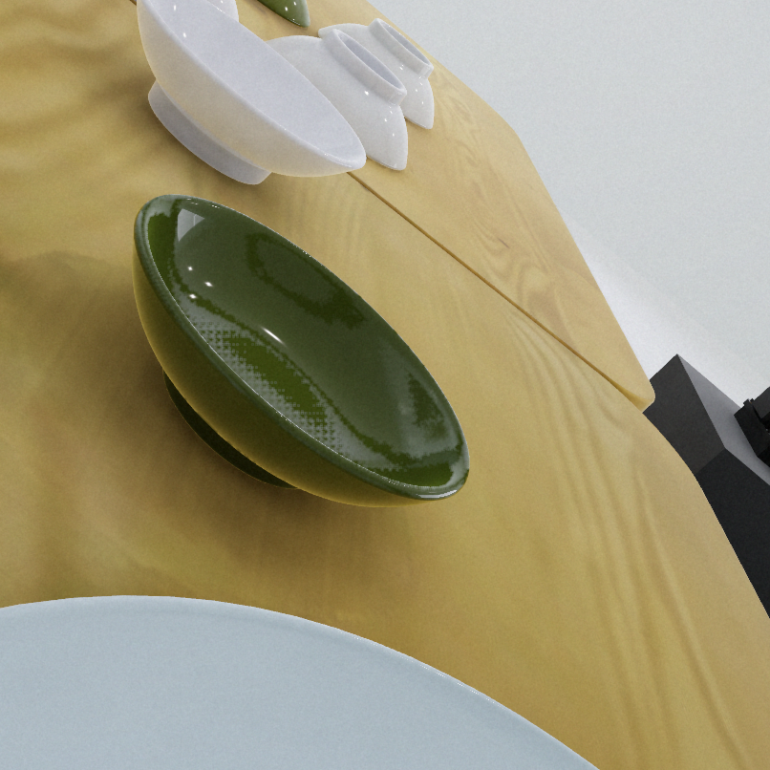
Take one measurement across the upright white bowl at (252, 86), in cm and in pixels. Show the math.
Real span ≈ 7.5 cm
Opposite edges: (137, 21), (322, 175)
Apparent span = √((322 - 137)² + (175 - 21)²) = 241 px
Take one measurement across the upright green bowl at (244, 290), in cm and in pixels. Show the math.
Real span ≈ 7.7 cm
Opposite edges: (133, 229), (425, 503)
Apparent span = √((425 - 133)² + (503 - 229)²) = 400 px
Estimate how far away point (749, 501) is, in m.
0.616
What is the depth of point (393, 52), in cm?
69.1
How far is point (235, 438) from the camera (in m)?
0.211
